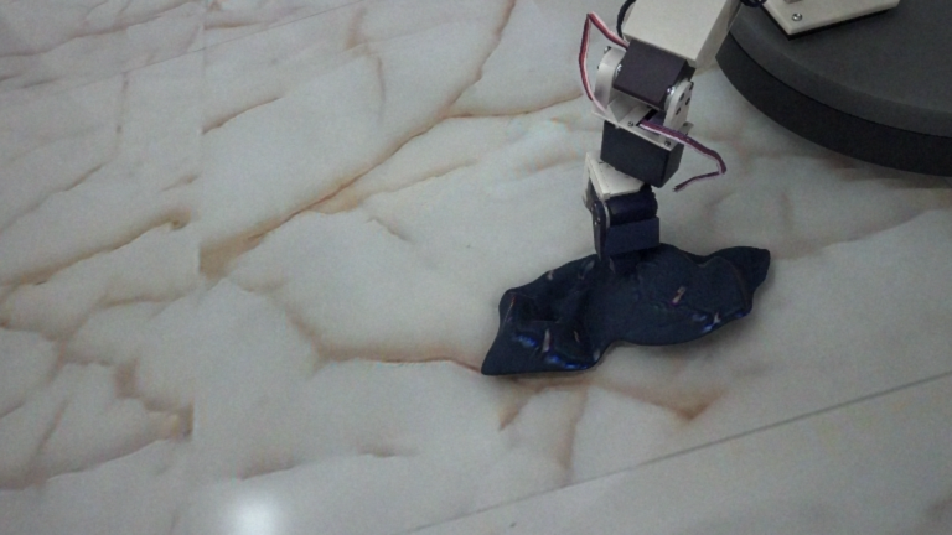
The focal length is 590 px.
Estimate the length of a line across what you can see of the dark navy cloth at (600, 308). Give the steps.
Actual size ≈ 20.5 cm
Opposite edges: (496, 336), (769, 263)
Size in the image = √((769 − 496)² + (336 − 263)²) = 283 px
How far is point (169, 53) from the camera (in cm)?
71.4
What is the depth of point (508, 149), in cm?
53.8
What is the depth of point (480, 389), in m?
0.418
